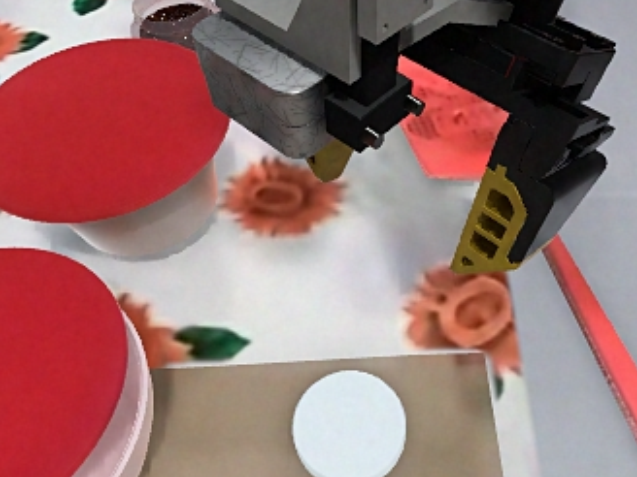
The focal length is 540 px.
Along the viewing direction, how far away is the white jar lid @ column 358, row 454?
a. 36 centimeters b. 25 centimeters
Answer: b
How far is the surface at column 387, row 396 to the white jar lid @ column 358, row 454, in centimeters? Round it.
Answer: 3 centimeters
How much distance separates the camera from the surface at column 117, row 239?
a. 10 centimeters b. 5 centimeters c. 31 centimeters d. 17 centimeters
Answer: c
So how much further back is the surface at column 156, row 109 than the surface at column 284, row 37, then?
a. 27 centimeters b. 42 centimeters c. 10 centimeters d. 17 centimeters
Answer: d
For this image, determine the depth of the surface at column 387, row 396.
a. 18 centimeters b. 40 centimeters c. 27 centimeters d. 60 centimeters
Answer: c
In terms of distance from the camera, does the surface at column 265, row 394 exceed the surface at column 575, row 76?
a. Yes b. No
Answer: a
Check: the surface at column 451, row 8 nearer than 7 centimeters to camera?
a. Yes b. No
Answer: b
